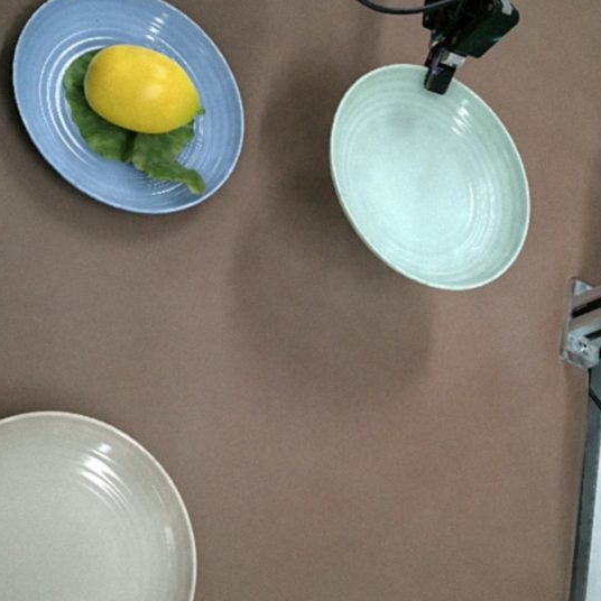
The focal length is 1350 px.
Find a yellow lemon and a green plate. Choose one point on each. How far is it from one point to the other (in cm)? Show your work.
Yellow lemon: at (151, 85), depth ≈ 103.9 cm
Green plate: at (468, 214), depth ≈ 114.7 cm
Difference in the image plane ≈ 26.9 cm
Depth difference = 114.7 - 103.9 = 10.8 cm
Straight-line distance = √(difference in the image plane² + depth difference²) = √(26.9² + 10.8²) = 29.0 cm
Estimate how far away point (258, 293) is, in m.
1.12
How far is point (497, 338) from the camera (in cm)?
124.8
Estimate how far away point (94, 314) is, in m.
1.03
